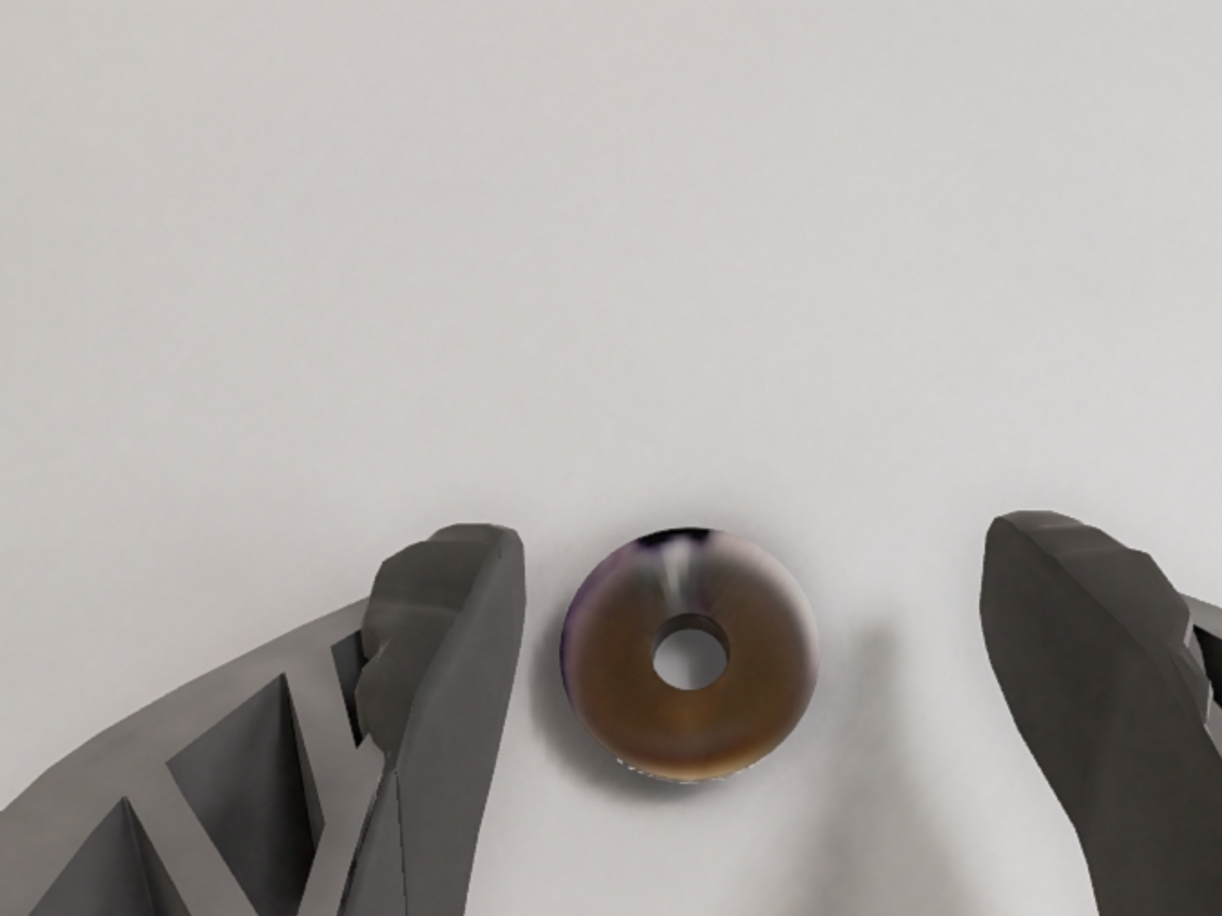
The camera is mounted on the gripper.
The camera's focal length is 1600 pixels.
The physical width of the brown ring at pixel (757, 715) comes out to 0.8 in.
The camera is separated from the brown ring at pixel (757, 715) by 5.1 in.
